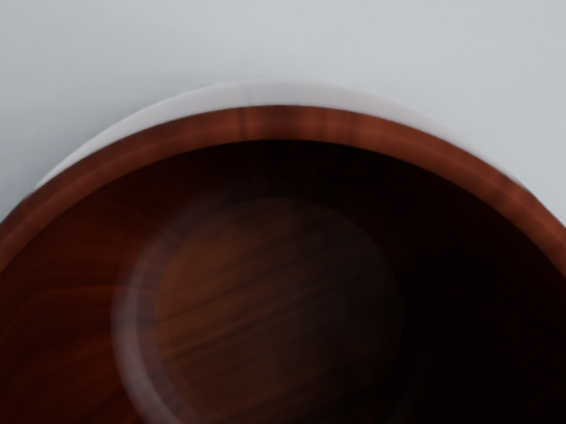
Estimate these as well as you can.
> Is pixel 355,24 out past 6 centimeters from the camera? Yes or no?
Yes.
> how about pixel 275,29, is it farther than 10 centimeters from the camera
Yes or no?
Yes.
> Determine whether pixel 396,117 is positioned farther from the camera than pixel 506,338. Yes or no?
No.
